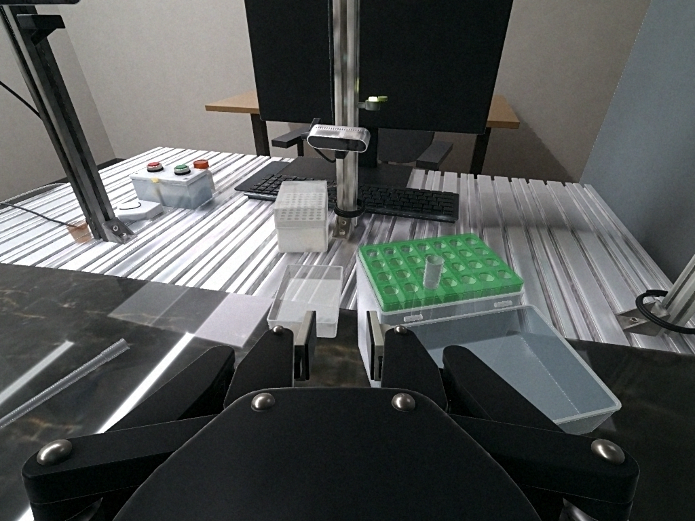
**Question:** What is the distance between the camera and the white pipette tip box at 303,205 in inches?
**Answer:** 20.7

**Question:** Is it the point at 643,395 or the point at 339,237 that's closer to the gripper fingers?
**Answer:** point at 643,395

**Question:** How far do I need to slide sideways to line up with the white pipette tip box at 303,205 in inches?
**Answer:** 2.6 left

**Question:** What is the forward (approach-axis) distance from the jaw tips to the point at 677,292 in inches?
**Answer:** 8.2

